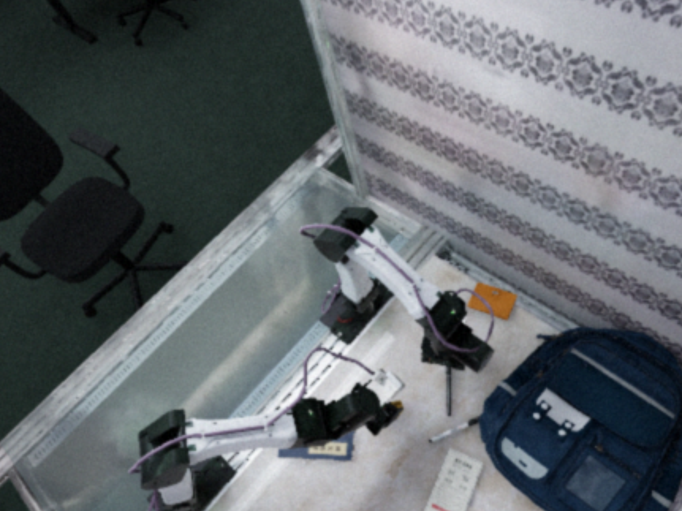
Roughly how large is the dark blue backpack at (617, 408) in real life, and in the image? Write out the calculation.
Actual size ≈ 44.9 cm
Edge pixels: (530, 499), (672, 352)
Size in the image = √((672 − 530)² + (499 − 352)²) = 204 px
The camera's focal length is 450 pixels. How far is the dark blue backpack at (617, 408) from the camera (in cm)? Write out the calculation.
Depth = focal length × actual size / size in the image = 450 × 44.9 / 204 = 99.0 cm
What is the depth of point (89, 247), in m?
1.91
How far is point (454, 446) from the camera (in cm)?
103.8
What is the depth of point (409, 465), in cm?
103.7
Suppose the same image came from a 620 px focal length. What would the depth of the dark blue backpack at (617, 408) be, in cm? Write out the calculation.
Depth = focal length × actual size / size in the image = 620 × 44.9 / 204 = 136.5 cm
